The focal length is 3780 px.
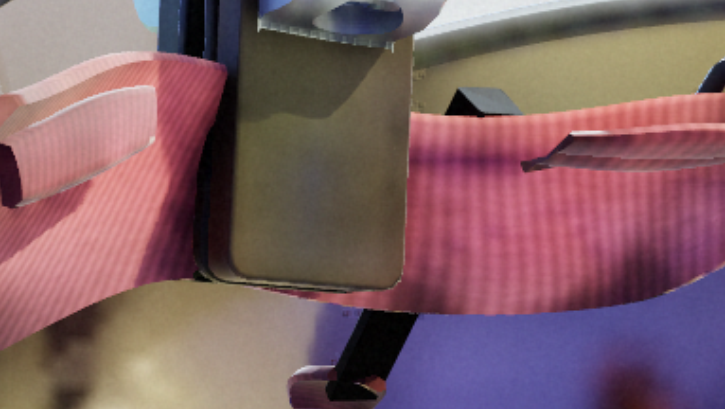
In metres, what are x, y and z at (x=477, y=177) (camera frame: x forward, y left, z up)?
(0.404, -0.012, 0.003)

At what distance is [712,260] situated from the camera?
405 millimetres

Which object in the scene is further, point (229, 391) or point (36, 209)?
point (229, 391)

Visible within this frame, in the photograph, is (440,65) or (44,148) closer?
(44,148)

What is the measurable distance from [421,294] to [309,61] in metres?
0.031

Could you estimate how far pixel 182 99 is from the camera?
15.26 inches

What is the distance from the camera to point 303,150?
393 mm

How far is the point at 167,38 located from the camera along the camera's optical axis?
0.403 m

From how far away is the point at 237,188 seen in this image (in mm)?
389

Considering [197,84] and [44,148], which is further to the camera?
[197,84]

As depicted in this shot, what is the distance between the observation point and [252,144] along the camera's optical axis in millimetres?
390

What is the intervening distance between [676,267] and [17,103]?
0.304 ft

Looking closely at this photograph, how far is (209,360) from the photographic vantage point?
0.471m

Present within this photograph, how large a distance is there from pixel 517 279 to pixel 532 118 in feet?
0.062

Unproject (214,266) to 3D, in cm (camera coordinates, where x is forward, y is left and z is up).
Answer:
(39.1, 1.5, -0.6)

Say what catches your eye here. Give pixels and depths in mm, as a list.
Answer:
- red collar (114, 158): 364 mm

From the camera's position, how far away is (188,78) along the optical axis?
0.387m
